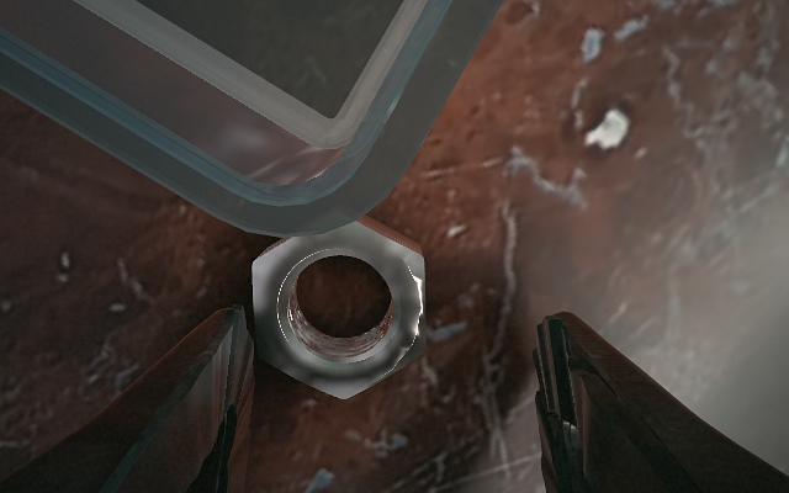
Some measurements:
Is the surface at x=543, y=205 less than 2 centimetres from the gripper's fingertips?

No.

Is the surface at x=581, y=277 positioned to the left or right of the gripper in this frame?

Right.

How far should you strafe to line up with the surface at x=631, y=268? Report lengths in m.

Right by 0.036 metres.

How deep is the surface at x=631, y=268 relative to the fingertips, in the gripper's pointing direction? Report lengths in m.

0.012 metres.

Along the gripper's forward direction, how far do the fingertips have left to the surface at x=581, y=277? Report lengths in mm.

11 millimetres.

